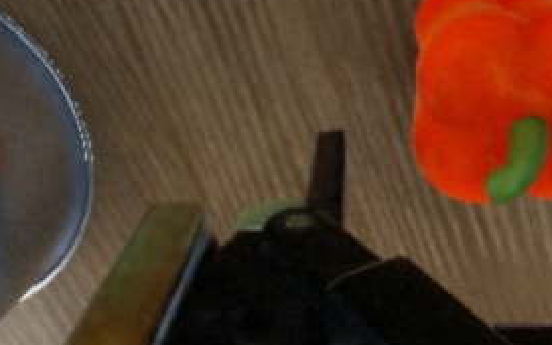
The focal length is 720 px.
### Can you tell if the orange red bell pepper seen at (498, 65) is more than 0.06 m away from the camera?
Yes.

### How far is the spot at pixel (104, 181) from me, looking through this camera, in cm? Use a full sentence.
Along the camera's viewing axis, the spot at pixel (104, 181) is 22.6 cm out.

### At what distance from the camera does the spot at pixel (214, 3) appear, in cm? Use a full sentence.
The distance between the lens and the spot at pixel (214, 3) is 19.8 cm.

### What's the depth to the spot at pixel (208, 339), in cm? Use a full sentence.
From where the picture was taken, the spot at pixel (208, 339) is about 11.8 cm away.

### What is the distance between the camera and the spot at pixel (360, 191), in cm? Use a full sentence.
The z-distance from the camera to the spot at pixel (360, 191) is 21.9 cm.

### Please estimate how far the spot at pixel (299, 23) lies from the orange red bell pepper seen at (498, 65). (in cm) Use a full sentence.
Measured in 3D, the distance from the spot at pixel (299, 23) to the orange red bell pepper seen at (498, 65) is 7.4 cm.

